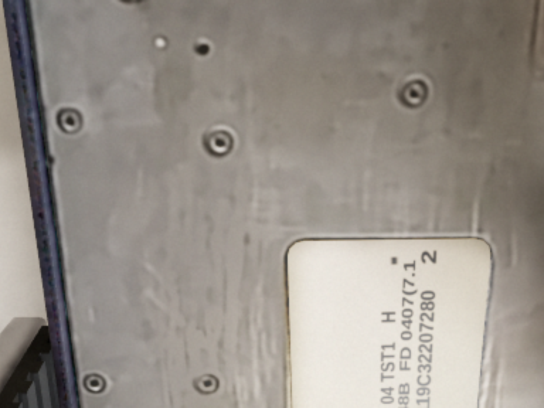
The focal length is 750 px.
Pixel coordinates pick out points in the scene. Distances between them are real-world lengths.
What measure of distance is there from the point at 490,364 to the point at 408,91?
3.8 cm

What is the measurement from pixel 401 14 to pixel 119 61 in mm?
31

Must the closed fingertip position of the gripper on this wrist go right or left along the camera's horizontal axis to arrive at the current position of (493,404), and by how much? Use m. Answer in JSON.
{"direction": "right", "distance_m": 0.022}

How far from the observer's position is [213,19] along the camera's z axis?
80 mm

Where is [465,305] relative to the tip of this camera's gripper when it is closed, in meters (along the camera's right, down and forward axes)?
(0.016, -0.009, -0.022)

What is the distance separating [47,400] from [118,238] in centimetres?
2.3

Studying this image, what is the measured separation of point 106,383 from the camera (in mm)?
98

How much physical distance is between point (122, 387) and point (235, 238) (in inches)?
1.03

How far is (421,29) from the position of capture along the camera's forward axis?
8.0 centimetres

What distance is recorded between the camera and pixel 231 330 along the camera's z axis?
0.310ft

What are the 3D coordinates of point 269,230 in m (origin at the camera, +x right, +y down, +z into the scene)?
(0.000, 0.003, 0.089)

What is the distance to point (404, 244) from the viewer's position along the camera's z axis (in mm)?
89

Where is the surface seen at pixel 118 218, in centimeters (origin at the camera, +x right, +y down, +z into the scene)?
(-1.8, 0.2, 8.9)

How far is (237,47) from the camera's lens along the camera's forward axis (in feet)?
0.27

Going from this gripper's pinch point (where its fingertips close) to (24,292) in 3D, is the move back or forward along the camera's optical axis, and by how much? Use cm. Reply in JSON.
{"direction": "forward", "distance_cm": 2.7}

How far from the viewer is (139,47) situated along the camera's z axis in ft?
0.27

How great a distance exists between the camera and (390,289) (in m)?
0.09

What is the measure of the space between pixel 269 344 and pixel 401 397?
0.02 m

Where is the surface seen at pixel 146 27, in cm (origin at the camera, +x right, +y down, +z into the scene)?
(-1.3, -1.9, 8.1)

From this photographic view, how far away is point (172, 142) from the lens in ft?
0.28

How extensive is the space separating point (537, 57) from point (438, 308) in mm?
32

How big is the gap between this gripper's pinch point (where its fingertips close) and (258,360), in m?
0.02
